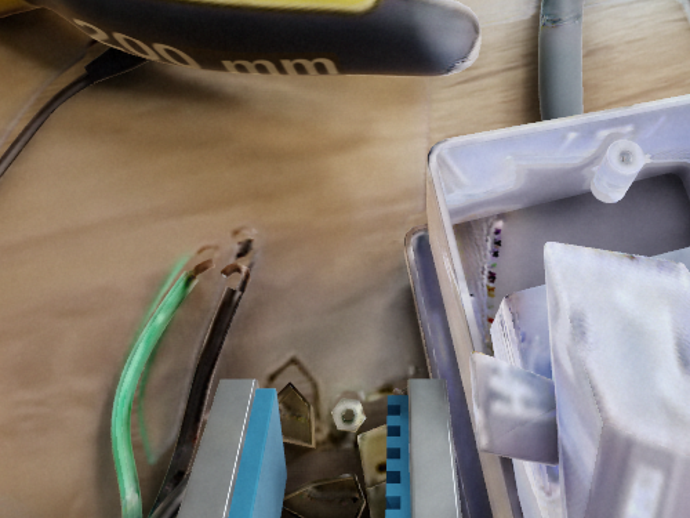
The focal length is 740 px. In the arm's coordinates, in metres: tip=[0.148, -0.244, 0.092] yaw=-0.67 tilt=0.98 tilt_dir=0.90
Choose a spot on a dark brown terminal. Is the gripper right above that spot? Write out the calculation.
Dark brown terminal: at (329, 495)
Going straight down, the gripper lands at: (348, 451)
Gap right in the picture: about -0.003 m
Gap up in the picture: about -0.009 m
Picture right, in the arm's axes = (cos(yaw), sin(yaw)) = (cos(-0.67), sin(-0.67)) = (0.784, -0.621)
Picture up, in the arm's axes = (-sin(yaw), cos(yaw)) = (0.621, 0.784)
Move = gap right * picture right + gap up * picture up = -0.003 * (0.784, -0.621) + (-0.009) * (0.621, 0.784) = (-0.008, -0.005) m
New position = tip + move = (0.148, -0.244) + (-0.008, -0.005) = (0.140, -0.249) m
Distance to move = sqrt((-0.008)^2 + (-0.005)^2) = 0.009 m
Lined up (within 0.02 m)? 0.009 < 0.02, so yes
